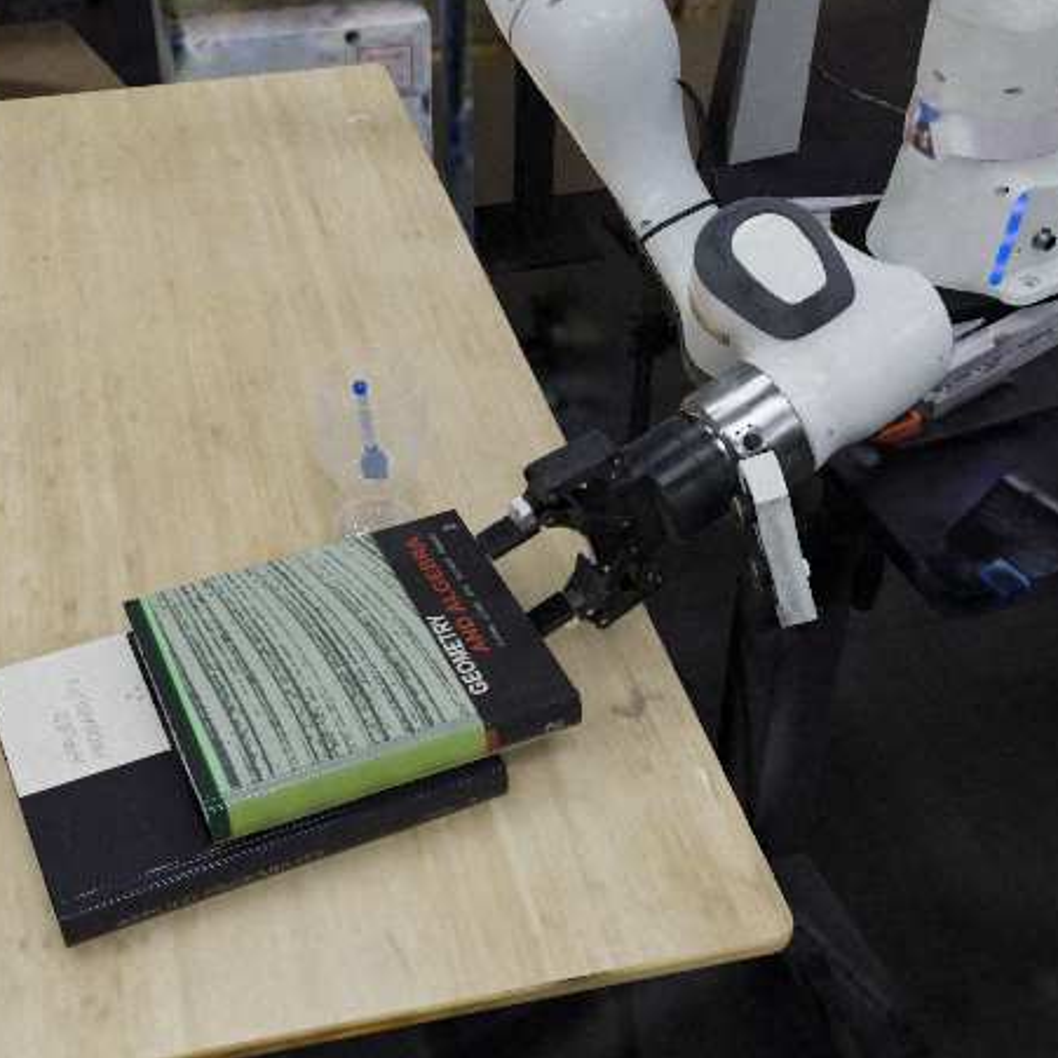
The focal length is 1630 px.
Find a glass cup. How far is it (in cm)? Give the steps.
Pixel: (383, 451)
Opposite edges: (314, 442), (431, 442)
Span in pixels = 431 - 314 = 117 px
Actual span ≈ 8.3 cm
Depth = focal length × actual span / span in pixels = 1630 × 8.3 / 117 = 115.6 cm
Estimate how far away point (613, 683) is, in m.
1.102
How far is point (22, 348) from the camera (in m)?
1.416
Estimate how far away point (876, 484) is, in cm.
120.2
